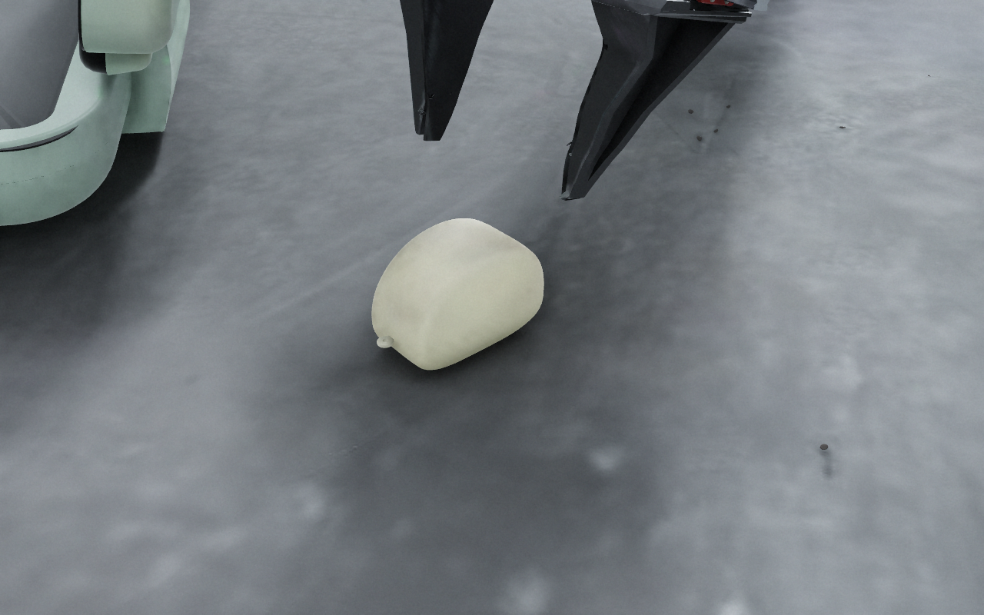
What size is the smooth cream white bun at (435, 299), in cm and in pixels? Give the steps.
Real span ≈ 6.5 cm
Edge pixels: (374, 331), (530, 250)
Span in pixels = √((530 − 374)² + (331 − 250)²) = 176 px
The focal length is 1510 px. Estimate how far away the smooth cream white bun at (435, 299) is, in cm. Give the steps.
Distance = focal length × real span ÷ span in pixels = 1510 × 6.5 ÷ 176 = 55.8 cm
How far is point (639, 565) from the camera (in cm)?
47.4
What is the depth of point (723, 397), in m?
0.54
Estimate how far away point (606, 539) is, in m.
0.48
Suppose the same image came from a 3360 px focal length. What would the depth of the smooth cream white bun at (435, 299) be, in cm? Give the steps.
Distance = focal length × real span ÷ span in pixels = 3360 × 6.5 ÷ 176 = 124.1 cm
